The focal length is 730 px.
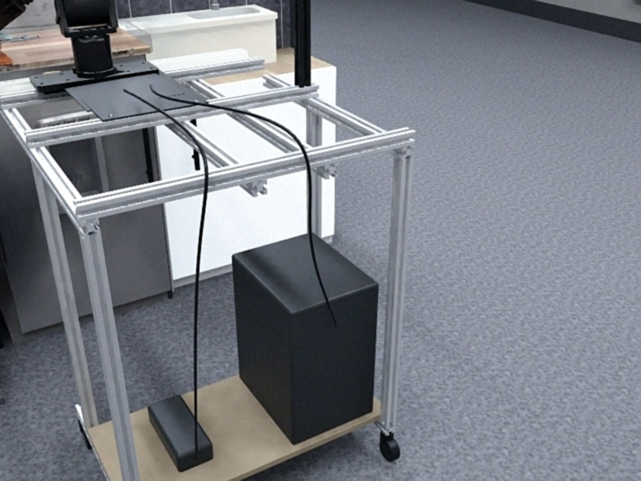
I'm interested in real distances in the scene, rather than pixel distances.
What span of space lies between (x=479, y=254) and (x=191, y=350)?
2.660 feet

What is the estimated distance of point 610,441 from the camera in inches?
51.83

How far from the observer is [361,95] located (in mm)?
3140

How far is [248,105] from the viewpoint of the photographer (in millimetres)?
1137

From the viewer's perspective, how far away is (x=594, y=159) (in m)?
2.507

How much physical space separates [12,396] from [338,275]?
731mm

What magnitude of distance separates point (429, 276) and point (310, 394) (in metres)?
0.743

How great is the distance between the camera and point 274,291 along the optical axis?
1.106 m

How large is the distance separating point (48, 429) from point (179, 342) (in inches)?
13.00

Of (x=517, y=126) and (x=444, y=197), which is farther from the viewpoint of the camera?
(x=517, y=126)

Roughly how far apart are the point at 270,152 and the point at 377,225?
0.465 m

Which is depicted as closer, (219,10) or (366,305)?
(366,305)

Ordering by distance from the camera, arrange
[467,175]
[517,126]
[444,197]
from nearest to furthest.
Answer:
[444,197] < [467,175] < [517,126]

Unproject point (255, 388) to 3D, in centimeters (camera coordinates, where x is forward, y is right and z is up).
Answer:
(126.7, -11.3, -25.8)

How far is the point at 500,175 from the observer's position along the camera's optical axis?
237.8cm

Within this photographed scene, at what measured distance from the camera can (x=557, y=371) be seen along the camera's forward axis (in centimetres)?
149.2

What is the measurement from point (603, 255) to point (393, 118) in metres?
1.181

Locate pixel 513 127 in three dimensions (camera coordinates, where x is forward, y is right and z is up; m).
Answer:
(2.789, 0.741, 0.434)

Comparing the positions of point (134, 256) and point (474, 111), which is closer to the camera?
point (134, 256)

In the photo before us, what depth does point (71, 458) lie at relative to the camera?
1.276 meters

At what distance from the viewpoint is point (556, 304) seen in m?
1.710

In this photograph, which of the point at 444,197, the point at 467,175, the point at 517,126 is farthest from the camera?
the point at 517,126

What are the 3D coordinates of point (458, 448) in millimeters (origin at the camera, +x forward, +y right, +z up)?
(1299, 247, -372)
